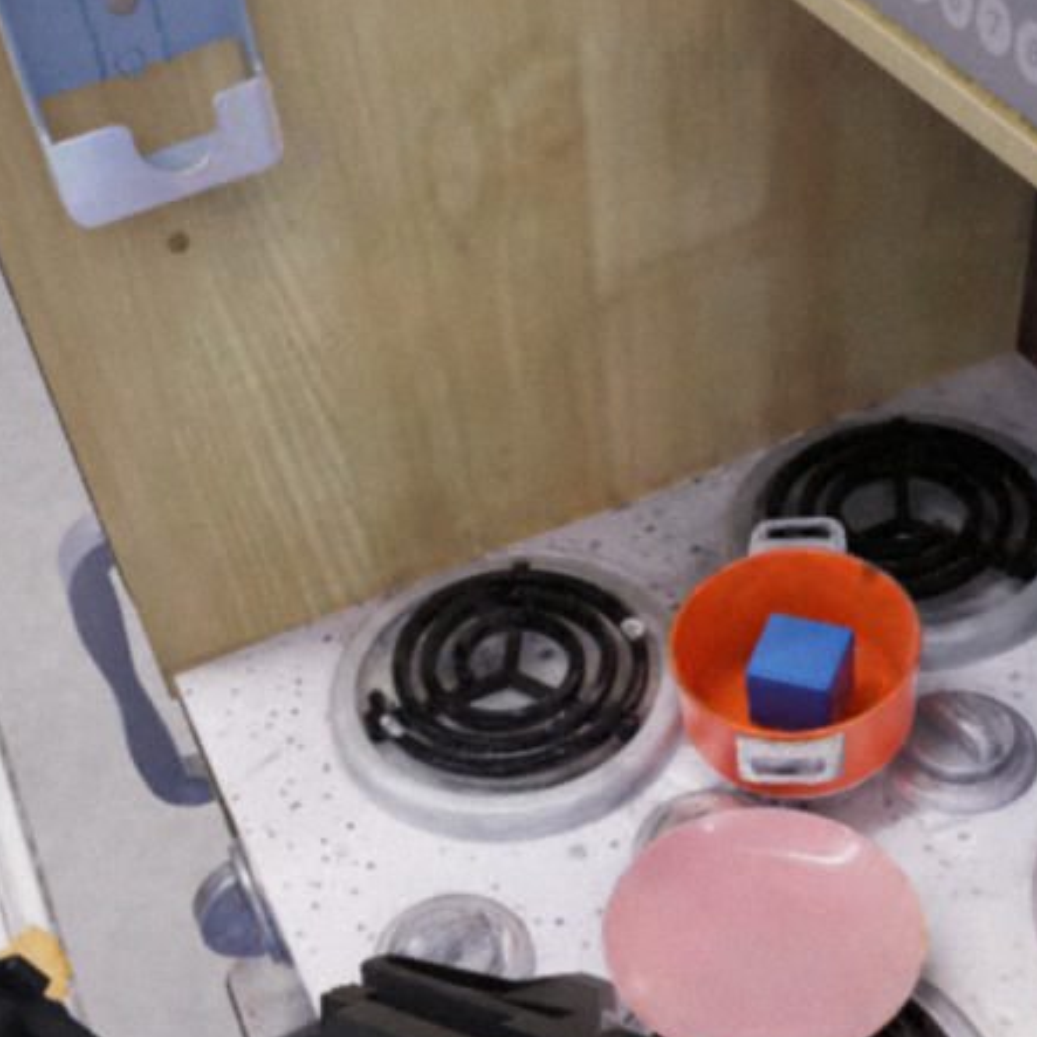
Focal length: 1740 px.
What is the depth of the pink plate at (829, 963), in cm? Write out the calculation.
Real size ≈ 9.8 cm
Edges: (601, 937), (926, 937)
Size in pixels = 926 - 601 = 325 px
Depth = focal length × real size / size in pixels = 1740 × 9.8 / 325 = 52.5 cm
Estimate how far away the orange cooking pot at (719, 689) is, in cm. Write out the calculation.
Real size ≈ 9.0 cm
Edges: (704, 761), (890, 575)
Size in pixels = √((890 - 704)² + (761 - 575)²) = 263 px
Depth = focal length × real size / size in pixels = 1740 × 9.0 / 263 = 59.5 cm
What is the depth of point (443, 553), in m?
0.692
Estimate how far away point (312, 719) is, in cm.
65.5
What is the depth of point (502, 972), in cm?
56.6
